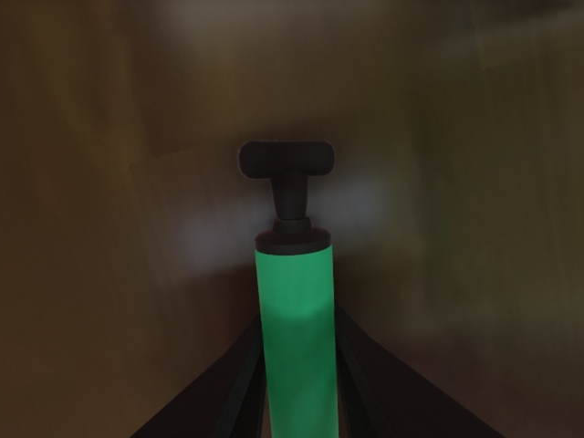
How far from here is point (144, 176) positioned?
0.410 ft

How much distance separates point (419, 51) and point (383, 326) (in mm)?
142

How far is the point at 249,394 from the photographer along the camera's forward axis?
8.7 centimetres

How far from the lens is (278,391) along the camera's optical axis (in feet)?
0.289

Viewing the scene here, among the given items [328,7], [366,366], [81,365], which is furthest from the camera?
[81,365]

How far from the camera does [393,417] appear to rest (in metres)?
0.043

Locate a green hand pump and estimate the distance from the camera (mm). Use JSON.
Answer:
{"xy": [280, 249], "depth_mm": 78}

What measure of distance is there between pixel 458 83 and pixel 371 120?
4.6 centimetres

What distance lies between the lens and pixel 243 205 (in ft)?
0.412

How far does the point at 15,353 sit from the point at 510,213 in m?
0.282

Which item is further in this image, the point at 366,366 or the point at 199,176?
the point at 199,176

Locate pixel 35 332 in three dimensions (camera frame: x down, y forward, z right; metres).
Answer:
(0.063, 0.135, -0.143)

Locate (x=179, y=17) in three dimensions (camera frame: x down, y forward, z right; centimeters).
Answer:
(-9.8, 11.7, -5.5)

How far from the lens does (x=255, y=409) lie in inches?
3.29

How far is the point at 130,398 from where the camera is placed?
0.453ft

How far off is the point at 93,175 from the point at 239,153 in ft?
0.319

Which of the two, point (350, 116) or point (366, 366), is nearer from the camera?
point (366, 366)

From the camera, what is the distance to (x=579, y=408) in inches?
5.26
